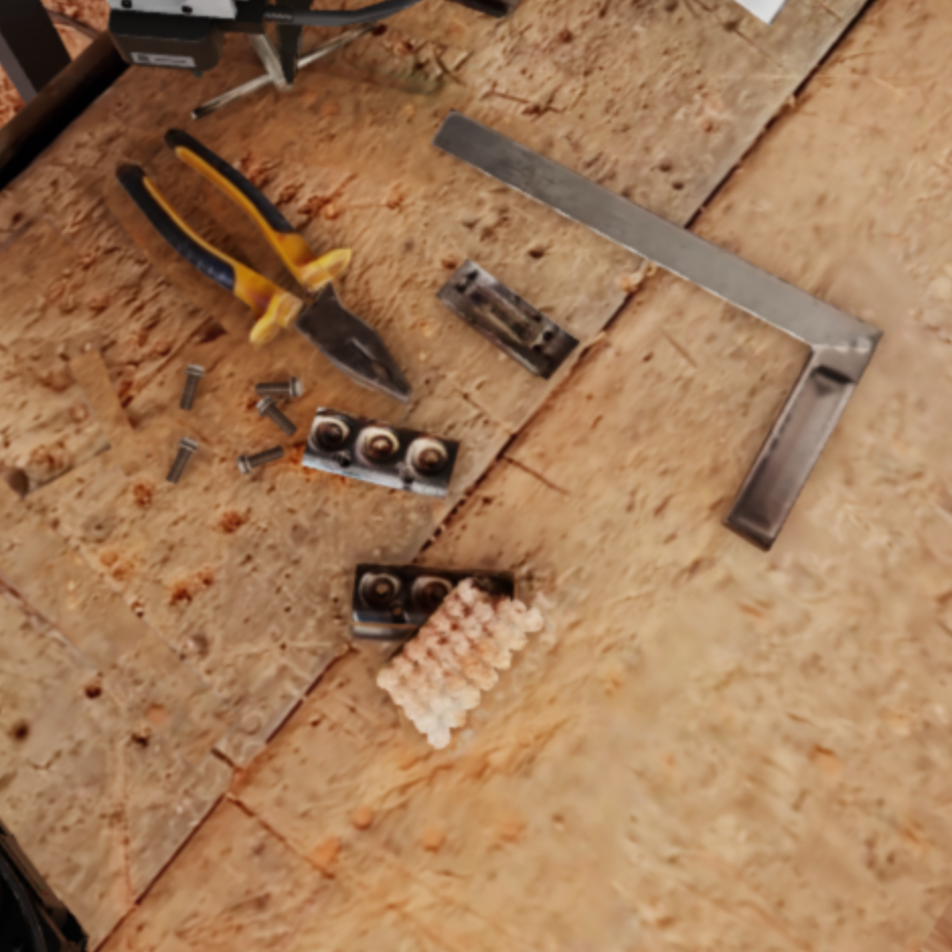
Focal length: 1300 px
the bumpy rectangular block max extent (inches)	3.1
width across the metal plate seen at (359, 442) (inches)	1.4
width of the bumpy rectangular block (inches)	2.0
approx. length of the metal plate seen at (359, 442) (inches)	3.3
the metal square ruler seen at (776, 491) to the bumpy rectangular block seen at (424, 673) dist (inches)	8.7
